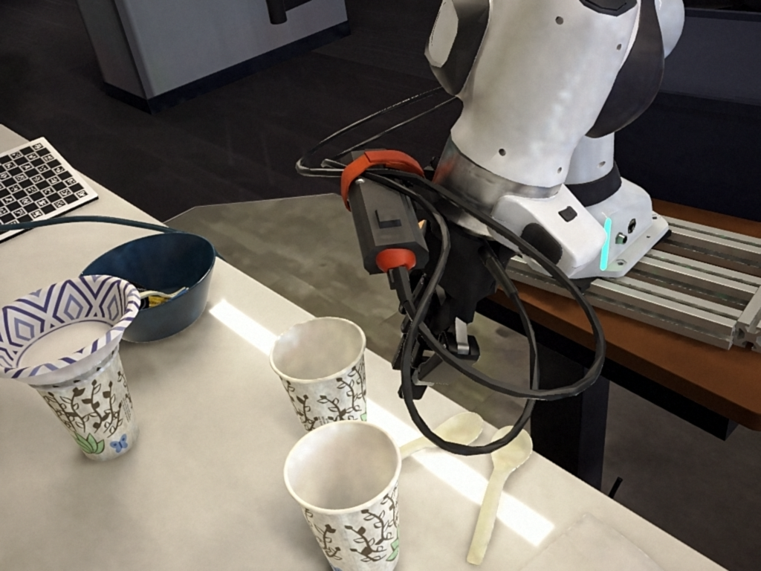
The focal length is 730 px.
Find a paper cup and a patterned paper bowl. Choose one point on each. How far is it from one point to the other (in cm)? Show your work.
Paper cup: pixel (301, 361), depth ≈ 71.3 cm
Patterned paper bowl: pixel (71, 317), depth ≈ 73.4 cm
Offset in the image plane ≈ 23.5 cm
Depth offset = 73.4 - 71.3 = 2.1 cm
Straight-line distance = sqrt(offset in the image plane^2 + depth offset^2) = sqrt(23.5^2 + 2.1^2) = 23.6 cm
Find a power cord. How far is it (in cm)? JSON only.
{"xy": [142, 224], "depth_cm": 104.4}
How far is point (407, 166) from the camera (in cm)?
53.4
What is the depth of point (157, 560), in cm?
63.9
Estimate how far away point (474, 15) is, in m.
0.497
